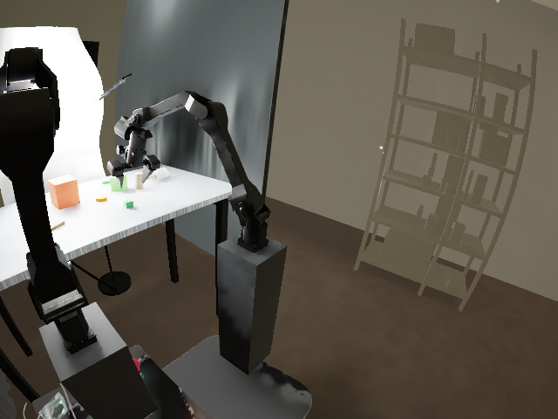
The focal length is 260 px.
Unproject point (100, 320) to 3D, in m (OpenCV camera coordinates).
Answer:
(-0.332, 0.207, 0.378)

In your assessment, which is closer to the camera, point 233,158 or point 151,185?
point 233,158

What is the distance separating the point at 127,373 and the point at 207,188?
33.25 inches

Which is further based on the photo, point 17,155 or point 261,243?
point 261,243

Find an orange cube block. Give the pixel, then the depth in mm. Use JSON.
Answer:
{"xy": [62, 195], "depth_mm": 725}

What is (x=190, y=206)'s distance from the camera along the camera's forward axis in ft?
3.02

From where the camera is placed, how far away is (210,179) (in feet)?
4.07

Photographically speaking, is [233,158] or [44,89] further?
[233,158]

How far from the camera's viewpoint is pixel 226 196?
1094mm

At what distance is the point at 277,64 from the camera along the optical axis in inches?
48.95

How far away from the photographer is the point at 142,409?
0.40m

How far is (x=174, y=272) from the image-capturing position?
1558 mm

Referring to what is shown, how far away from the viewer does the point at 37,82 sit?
182mm

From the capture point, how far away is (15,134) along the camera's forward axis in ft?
0.47

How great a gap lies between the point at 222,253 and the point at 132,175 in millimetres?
823

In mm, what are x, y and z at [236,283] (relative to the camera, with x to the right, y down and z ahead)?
(-117, 203, 698)

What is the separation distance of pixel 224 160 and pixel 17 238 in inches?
28.09

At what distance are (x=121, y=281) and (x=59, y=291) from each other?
1408mm
